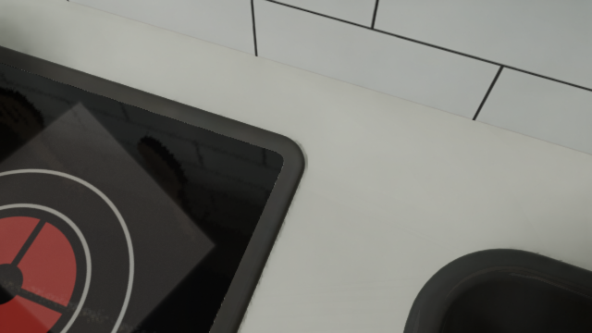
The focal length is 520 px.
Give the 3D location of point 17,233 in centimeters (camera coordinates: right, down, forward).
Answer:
(-10.1, 2.4, 19.0)

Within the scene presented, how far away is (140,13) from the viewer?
239 millimetres

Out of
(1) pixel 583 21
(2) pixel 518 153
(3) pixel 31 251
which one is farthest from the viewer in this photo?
(2) pixel 518 153

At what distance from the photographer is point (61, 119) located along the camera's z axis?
21.4cm

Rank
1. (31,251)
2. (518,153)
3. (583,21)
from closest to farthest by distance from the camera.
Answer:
(583,21) → (31,251) → (518,153)

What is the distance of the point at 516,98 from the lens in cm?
19.9

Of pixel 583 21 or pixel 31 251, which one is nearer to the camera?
pixel 583 21

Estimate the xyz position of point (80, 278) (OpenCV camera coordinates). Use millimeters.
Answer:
(-75, 39, 182)

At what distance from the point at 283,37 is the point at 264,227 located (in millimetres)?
81

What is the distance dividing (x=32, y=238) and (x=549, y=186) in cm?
19.6

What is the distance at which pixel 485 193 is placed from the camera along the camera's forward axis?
202mm

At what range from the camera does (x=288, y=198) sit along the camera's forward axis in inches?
7.78

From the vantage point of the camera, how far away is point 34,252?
186 mm

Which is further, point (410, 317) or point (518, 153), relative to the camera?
point (518, 153)

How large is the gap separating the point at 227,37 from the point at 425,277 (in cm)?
13.2

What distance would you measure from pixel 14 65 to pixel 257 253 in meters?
0.139

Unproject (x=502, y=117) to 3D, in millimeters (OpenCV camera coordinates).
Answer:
(84, -20, 211)

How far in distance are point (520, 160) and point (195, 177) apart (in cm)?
12.9

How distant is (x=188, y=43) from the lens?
239 mm

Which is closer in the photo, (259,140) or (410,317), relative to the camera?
(410,317)

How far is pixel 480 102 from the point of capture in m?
0.208

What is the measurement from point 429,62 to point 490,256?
0.075m

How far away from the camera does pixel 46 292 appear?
0.179 metres
